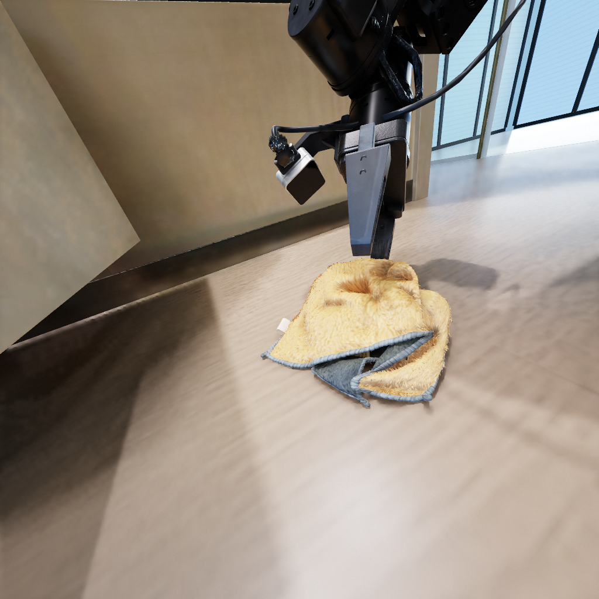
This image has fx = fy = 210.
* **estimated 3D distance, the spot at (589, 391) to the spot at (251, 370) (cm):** 22
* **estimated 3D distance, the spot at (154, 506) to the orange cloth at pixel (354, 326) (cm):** 17
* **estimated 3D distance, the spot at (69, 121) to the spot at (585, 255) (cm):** 63
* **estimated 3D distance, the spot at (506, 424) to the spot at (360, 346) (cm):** 9
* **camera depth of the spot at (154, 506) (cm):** 12
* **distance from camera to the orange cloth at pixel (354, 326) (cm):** 17
